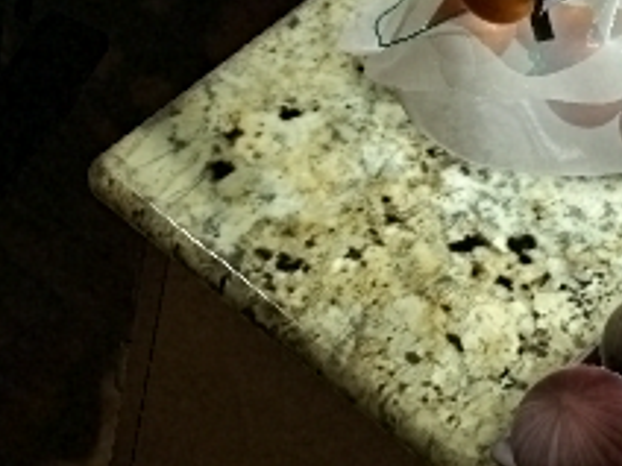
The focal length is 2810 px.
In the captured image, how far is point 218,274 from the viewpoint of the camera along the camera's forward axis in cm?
201.1

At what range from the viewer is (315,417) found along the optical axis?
2.095m

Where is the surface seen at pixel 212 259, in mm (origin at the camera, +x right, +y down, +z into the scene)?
(-70, 19, 2014)

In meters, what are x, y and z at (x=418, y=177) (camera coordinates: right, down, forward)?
(0.080, -0.041, 2.087)

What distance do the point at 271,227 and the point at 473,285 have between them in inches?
6.01

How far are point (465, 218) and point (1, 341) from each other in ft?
3.578

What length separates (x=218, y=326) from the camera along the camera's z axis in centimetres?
211.5

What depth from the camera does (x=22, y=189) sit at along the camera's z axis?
125.49 inches

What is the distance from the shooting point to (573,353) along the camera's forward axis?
200.8 centimetres

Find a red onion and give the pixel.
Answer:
(579, 417)

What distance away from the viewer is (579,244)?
6.791 feet

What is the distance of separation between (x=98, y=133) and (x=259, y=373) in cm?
117.9

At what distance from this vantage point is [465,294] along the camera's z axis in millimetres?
2026

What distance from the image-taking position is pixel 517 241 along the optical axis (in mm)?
2063
